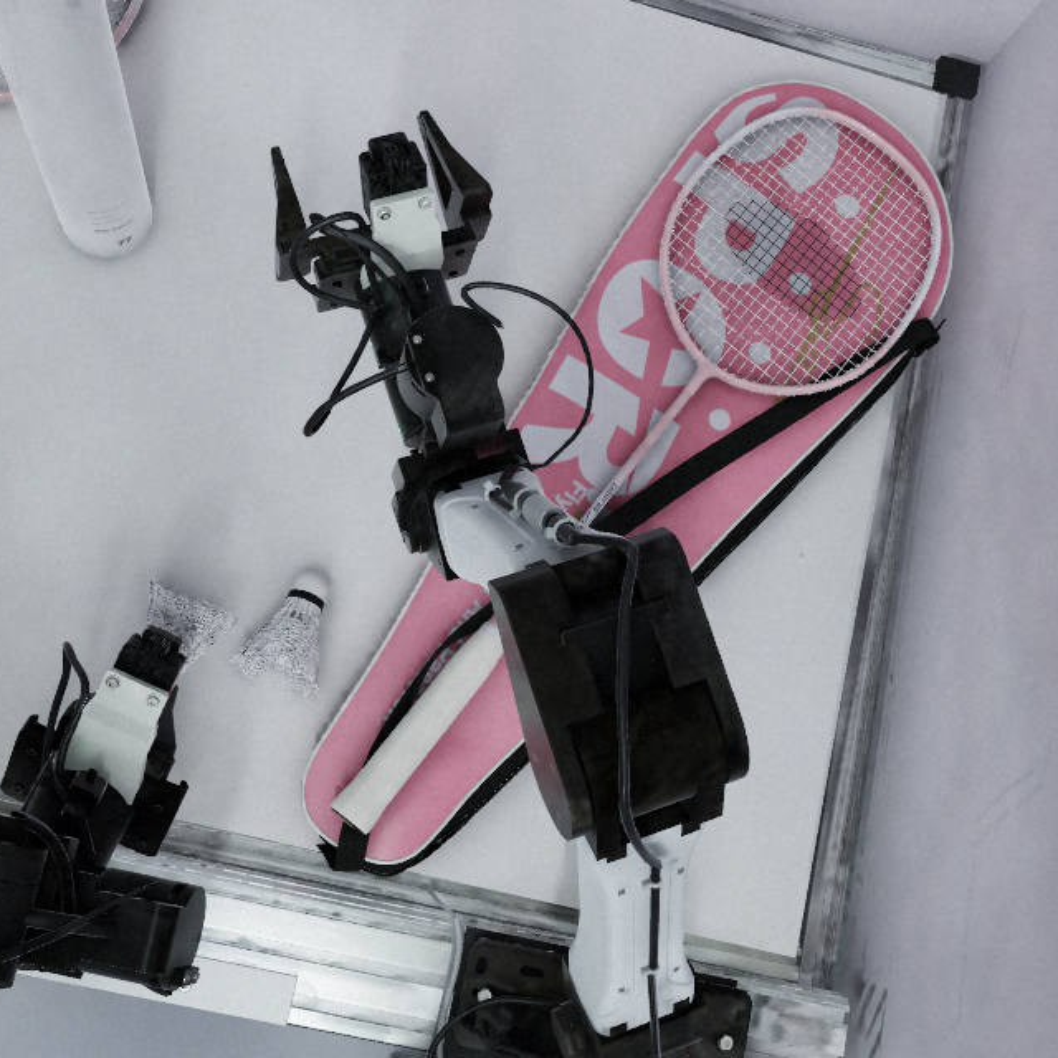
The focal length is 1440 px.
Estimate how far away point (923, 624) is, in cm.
107.8
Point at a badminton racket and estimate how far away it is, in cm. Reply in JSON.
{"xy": [703, 374], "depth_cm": 105.2}
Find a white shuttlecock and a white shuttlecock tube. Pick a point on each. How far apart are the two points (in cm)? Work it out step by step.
White shuttlecock: at (185, 632), depth ≈ 91.2 cm
White shuttlecock tube: at (98, 159), depth ≈ 90.0 cm
Difference across the image ≈ 30.1 cm
Depth difference = 91.2 - 90.0 = 1.2 cm
Straight-line distance = √(difference across the image² + depth difference²) = √(30.1² + 1.2²) = 30.1 cm
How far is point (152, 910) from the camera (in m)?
0.750
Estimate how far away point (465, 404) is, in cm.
80.6
